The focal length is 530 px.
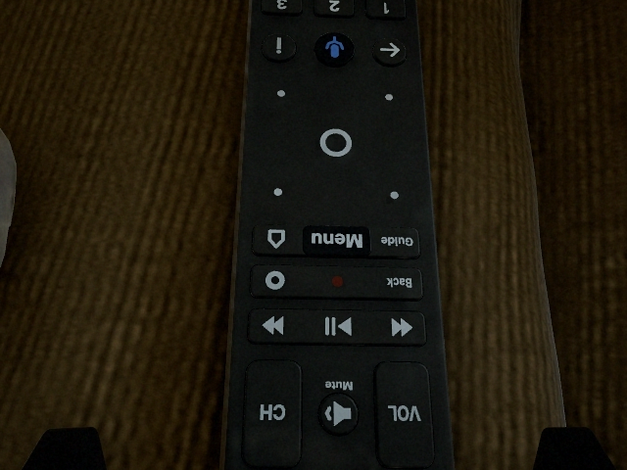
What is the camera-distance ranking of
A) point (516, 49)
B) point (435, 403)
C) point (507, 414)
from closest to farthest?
point (435, 403)
point (507, 414)
point (516, 49)

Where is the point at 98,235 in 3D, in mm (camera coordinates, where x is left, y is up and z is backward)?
(55, 0, -136)

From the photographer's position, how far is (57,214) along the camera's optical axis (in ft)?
0.46

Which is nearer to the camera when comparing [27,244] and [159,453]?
[159,453]

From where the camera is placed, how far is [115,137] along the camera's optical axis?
147 millimetres

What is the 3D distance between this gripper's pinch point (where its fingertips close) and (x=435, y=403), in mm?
26

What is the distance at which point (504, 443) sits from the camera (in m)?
0.12

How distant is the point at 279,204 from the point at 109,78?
77 mm

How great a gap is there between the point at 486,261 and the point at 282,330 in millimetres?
62

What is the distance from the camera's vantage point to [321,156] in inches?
4.79

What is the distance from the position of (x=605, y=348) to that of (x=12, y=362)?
159 millimetres

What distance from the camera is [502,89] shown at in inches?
6.51

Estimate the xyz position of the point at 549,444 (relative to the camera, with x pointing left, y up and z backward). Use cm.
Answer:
(-3.5, -3.1, -7.9)

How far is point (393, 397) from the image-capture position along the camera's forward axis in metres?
0.10

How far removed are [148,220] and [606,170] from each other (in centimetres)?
14.2

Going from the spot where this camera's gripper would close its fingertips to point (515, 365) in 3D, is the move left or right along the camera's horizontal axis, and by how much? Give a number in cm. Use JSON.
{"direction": "right", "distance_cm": 4.8}

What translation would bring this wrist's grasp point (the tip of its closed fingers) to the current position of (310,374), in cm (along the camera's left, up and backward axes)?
(0.1, 0.7, -1.2)

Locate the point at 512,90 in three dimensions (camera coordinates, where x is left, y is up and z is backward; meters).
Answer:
(-0.063, 0.046, -0.170)

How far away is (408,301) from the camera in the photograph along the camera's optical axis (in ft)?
0.36

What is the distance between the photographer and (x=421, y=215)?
11.7cm

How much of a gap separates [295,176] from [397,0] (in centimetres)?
5.8

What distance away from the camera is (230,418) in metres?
0.10

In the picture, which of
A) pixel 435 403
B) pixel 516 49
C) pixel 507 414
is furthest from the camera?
pixel 516 49

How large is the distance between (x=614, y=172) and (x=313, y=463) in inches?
5.34

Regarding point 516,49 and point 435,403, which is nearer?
point 435,403

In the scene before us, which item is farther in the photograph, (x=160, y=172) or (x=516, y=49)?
(x=516, y=49)
